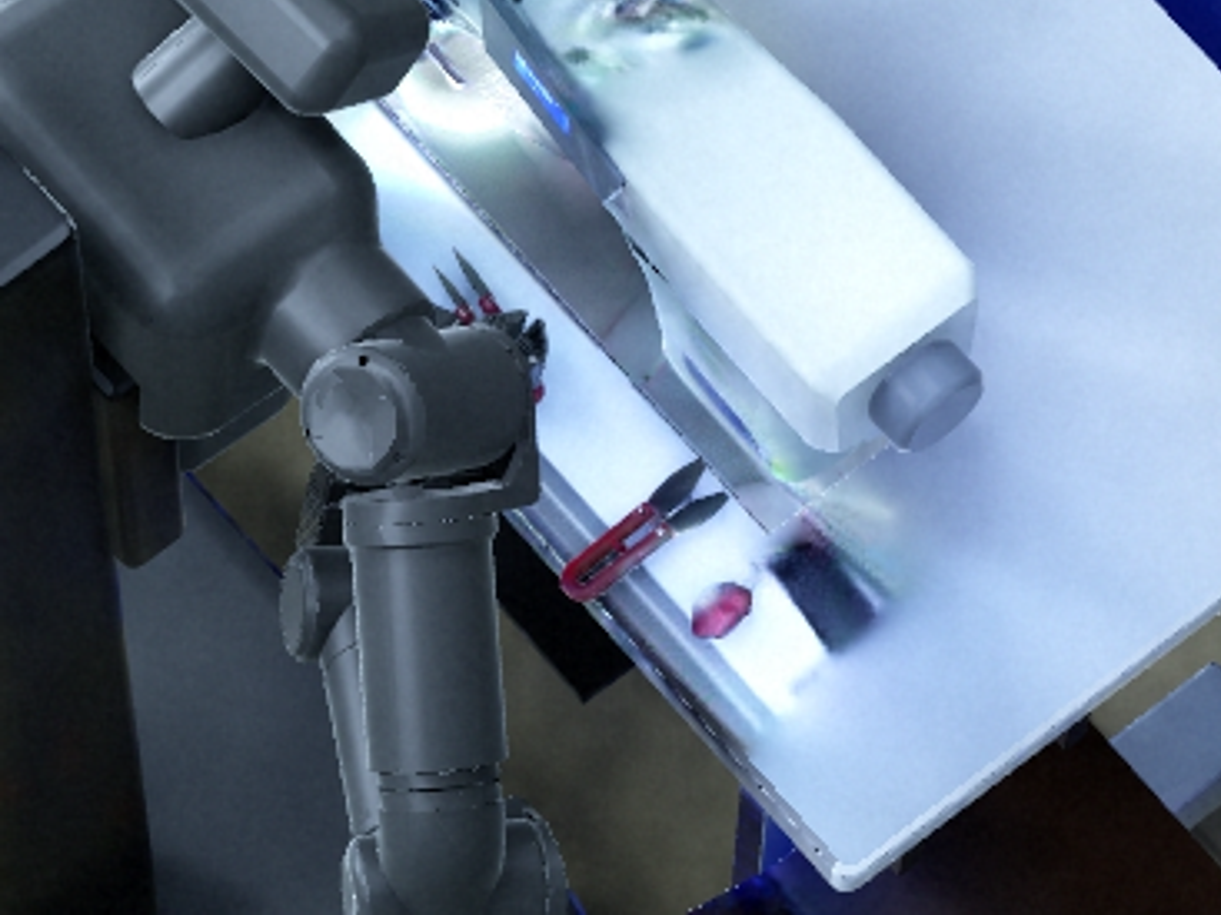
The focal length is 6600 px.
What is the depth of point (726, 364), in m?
4.405
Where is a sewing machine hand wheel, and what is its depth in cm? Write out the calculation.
Pixel: (906, 400)
Edge pixels: (885, 437), (968, 354)
Apparent size = sqrt((968 - 885)^2 + (437 - 354)^2) = 117 px
True size: about 7.7 cm
Depth = focal length * true size / apparent size = 6600 * 7.7 / 117 = 434.4 cm
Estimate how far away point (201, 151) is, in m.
3.974
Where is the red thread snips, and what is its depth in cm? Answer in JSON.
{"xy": [627, 560], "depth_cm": 445.1}
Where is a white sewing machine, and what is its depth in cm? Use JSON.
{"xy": [710, 317], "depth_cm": 436.2}
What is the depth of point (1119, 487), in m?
4.505
